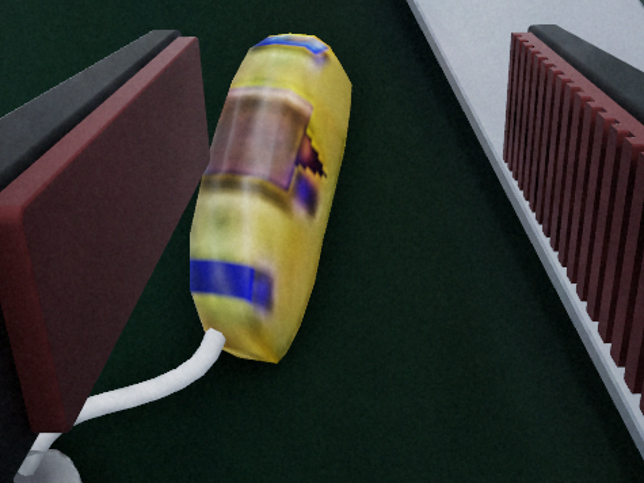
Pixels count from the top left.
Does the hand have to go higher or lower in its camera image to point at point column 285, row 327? That's a move down.
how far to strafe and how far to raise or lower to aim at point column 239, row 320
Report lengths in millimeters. 27mm left and 60mm down to line up with point column 239, row 320.
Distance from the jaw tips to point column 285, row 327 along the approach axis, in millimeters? It's 38mm.
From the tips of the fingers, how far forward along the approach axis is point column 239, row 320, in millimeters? 27mm more.
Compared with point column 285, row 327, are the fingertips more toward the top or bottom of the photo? The fingertips are closer to the top edge than point column 285, row 327.
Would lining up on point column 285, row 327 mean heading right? no
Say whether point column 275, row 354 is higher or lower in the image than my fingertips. In the image, point column 275, row 354 appears lower than the fingertips.
